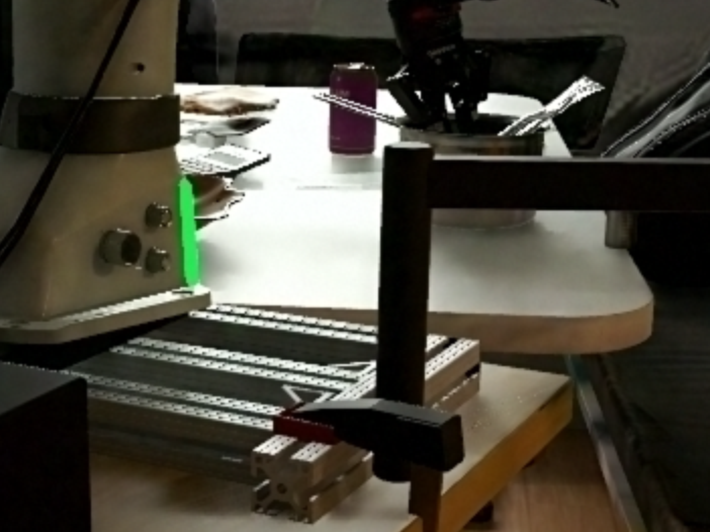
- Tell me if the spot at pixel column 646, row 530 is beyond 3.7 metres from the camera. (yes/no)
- no
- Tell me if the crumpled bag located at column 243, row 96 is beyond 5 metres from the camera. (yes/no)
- no
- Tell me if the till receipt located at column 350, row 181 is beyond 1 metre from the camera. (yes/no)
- yes
